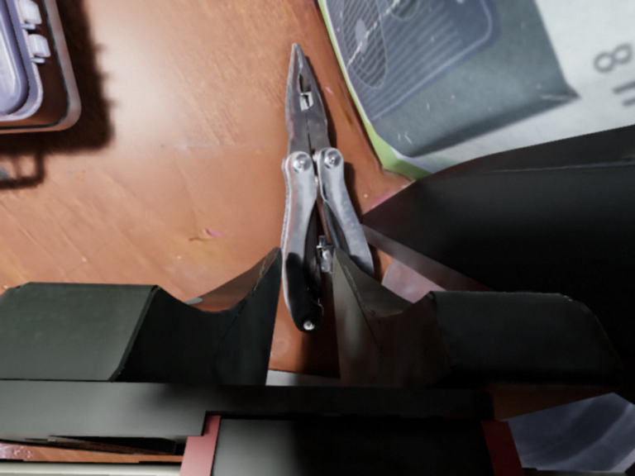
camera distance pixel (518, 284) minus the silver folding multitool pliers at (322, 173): -79 millimeters
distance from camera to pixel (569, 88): 74 millimeters
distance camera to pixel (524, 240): 97 millimeters
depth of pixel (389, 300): 84 millimeters
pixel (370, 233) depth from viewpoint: 179 millimeters
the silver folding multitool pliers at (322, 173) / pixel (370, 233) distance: 45 millimeters
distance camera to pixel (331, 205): 167 millimeters
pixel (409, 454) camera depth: 29 millimeters
